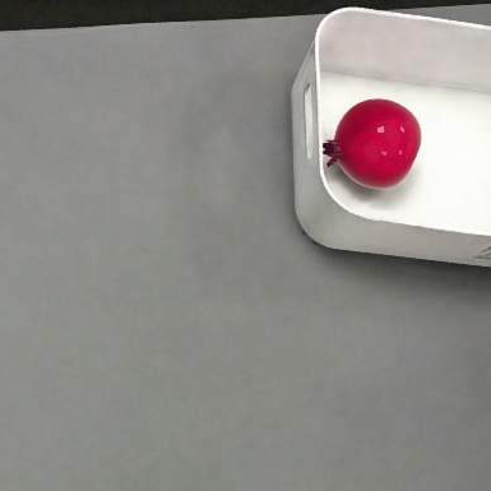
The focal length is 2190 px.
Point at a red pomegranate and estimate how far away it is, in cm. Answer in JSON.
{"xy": [389, 144], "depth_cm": 186.9}
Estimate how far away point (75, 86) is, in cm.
187.7
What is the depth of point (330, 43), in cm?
192.5
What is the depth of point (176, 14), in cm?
233.8
